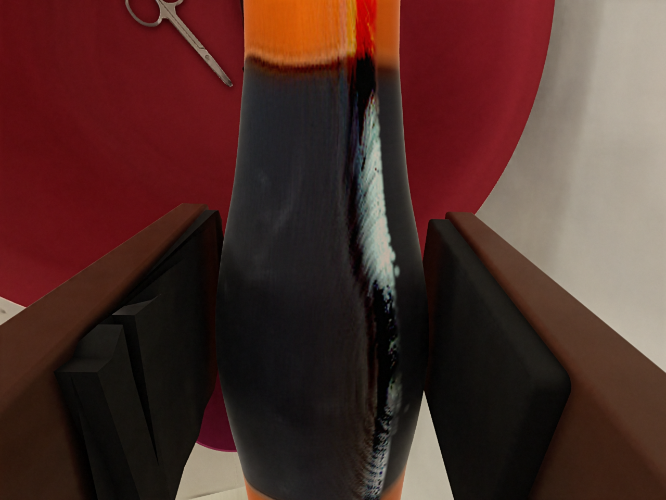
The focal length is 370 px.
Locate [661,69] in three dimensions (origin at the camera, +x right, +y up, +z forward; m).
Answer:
(0.176, 0.097, 0.198)

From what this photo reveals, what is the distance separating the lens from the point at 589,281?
240 millimetres

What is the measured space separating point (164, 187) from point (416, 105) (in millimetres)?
202

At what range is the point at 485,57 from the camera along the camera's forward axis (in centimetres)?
23.6

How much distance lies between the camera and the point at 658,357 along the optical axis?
204mm

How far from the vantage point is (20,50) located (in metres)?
0.22

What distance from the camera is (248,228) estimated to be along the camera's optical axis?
4.4cm

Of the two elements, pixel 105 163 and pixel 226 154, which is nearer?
pixel 105 163

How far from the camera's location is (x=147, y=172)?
272 millimetres

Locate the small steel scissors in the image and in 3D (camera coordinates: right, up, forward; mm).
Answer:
(162, 12), at (-118, 164, 255)

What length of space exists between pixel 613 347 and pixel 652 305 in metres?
0.24

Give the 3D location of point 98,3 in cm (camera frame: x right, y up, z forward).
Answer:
(-15.6, 16.3, 24.5)

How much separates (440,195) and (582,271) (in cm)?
10.9

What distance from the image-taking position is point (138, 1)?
252 millimetres

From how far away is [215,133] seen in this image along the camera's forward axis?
0.29m

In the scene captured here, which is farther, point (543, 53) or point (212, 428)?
point (212, 428)

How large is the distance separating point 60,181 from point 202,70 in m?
0.12

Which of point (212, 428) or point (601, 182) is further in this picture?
point (212, 428)
